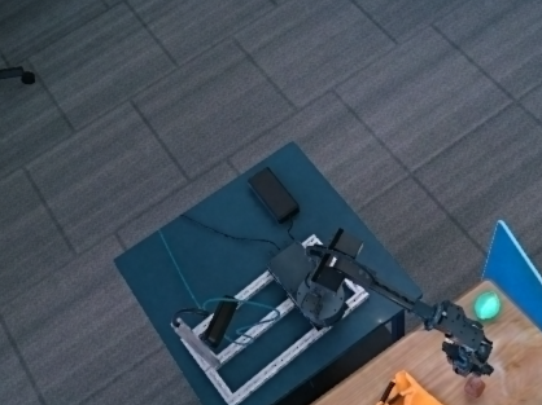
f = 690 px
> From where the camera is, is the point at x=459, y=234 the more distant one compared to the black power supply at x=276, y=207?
Yes
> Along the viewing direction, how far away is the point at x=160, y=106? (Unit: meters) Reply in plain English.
The depth is 2.83 m.
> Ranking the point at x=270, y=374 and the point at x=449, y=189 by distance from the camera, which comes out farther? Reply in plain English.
The point at x=449, y=189, I'd say.
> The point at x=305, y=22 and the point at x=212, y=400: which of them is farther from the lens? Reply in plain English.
The more distant is the point at x=305, y=22.
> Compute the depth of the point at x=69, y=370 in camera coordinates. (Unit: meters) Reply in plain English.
Looks like 2.36 m.
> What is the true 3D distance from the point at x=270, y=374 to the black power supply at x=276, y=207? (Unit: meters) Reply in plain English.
Estimated: 0.39 m.
